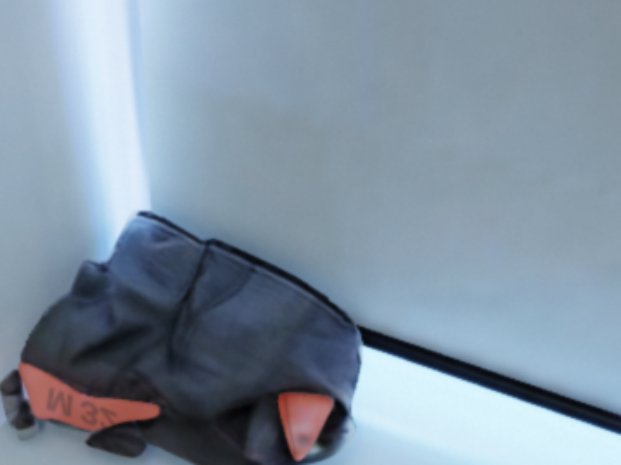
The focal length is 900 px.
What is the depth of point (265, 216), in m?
0.706
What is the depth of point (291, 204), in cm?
69.0
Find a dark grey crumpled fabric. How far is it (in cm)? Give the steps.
Location: (251, 410)
Edges: (41, 316), (357, 381)
Apparent size = sqrt((357 - 41)^2 + (381 - 316)^2) = 323 px
Actual size: about 24.2 cm
Depth = focal length * actual size / apparent size = 900 * 24.2 / 323 = 67.4 cm
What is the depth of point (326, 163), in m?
0.657
